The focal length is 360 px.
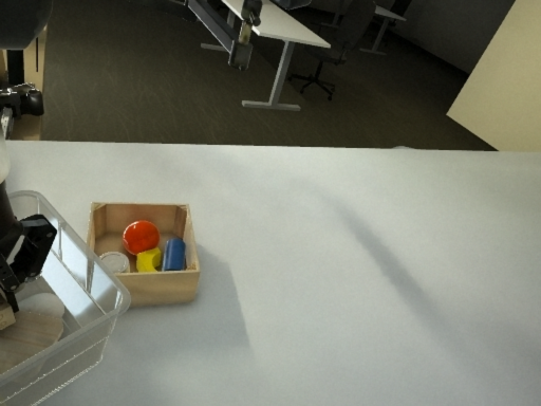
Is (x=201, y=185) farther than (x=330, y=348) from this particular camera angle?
Yes

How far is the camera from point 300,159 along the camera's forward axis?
870mm

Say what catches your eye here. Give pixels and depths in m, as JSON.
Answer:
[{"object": "round red-orange toy", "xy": [142, 235], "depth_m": 0.486}, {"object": "yellow toy", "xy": [147, 263], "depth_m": 0.473}, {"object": "blue cylinder", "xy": [173, 250], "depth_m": 0.502}]

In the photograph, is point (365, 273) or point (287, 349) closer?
point (287, 349)

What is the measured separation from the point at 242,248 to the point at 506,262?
574 millimetres

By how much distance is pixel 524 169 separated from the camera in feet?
4.05

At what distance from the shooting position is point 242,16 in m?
0.50

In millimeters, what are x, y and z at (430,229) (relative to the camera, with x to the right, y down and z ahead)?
(347, 58, 781)

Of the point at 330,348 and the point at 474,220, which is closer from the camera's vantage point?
the point at 330,348

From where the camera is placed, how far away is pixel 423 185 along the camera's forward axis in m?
0.94

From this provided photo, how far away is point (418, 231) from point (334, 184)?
0.20m

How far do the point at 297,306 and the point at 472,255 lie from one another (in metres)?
0.44

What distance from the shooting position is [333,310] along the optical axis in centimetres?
53.8

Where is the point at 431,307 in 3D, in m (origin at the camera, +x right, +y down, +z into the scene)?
(0.268, 0.173, 0.599)

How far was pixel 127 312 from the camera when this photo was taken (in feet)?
1.47

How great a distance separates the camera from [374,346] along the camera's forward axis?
0.51 m

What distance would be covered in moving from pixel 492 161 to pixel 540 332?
75.3 cm

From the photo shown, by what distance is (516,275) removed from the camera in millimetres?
735
